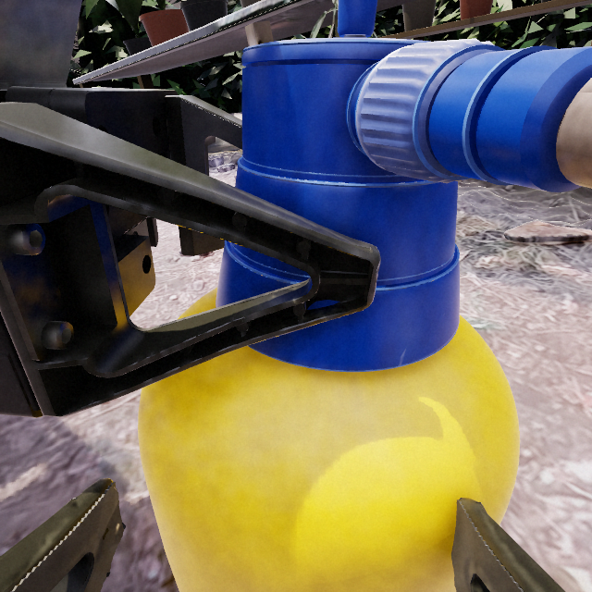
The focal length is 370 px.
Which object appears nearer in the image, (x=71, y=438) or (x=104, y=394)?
(x=104, y=394)

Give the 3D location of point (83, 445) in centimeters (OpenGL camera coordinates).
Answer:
(-17.5, -12.3, -30.2)

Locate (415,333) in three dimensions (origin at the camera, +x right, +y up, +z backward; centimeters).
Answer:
(3.0, -0.9, -9.1)

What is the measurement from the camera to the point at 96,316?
0.085 meters

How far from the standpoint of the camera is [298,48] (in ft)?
0.234

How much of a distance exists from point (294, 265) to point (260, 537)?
2.48 inches

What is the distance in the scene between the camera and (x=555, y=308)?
1.333 feet

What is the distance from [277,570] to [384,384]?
0.163 feet

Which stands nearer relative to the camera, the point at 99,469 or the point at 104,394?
the point at 104,394

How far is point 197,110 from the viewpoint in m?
0.133

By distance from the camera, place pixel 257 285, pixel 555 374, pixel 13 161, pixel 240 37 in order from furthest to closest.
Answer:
pixel 240 37, pixel 555 374, pixel 257 285, pixel 13 161

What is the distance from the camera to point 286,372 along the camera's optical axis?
0.095 m

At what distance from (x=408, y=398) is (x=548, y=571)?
20.8 centimetres

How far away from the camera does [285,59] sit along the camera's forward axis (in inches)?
2.90

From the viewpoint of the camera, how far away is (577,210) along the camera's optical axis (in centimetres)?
64.3

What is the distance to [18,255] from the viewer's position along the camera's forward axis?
0.216ft
